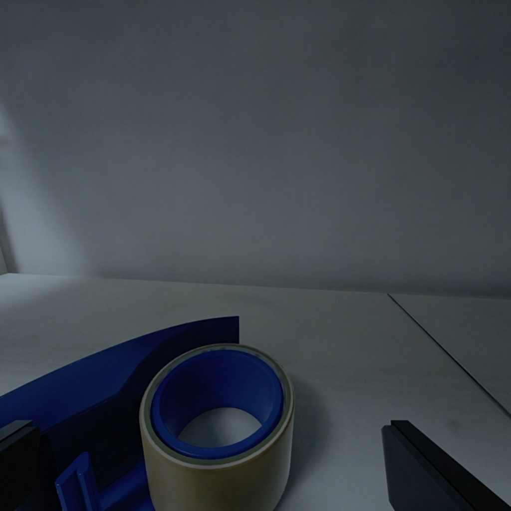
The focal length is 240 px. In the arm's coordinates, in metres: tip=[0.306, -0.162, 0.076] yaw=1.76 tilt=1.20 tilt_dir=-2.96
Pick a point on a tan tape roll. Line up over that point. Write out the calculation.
Tan tape roll: pixel (243, 475)
Going straight down, the gripper lands: below the picture
Error right in the picture ≈ 0.006 m
Error up in the picture ≈ 0.031 m
Picture right, in the arm's axes = (cos(yaw), sin(yaw)) = (cos(1.76), sin(1.76)) = (-0.188, 0.982)
Picture up, in the arm's axes = (-sin(yaw), cos(yaw)) = (-0.982, -0.188)
Move = error right · picture right + error up · picture up = 0.006 · (-0.188, 0.982) + 0.031 · (-0.982, -0.188) = (-0.032, 0.000) m
Goal = tip + move = (0.306, -0.162) + (-0.032, 0.000) = (0.274, -0.162) m
Length of the move = √((-0.032)² + 0.000²) = 0.032 m
Already lined up (within 0.02 m)? 0.032 ≥ 0.02, so no
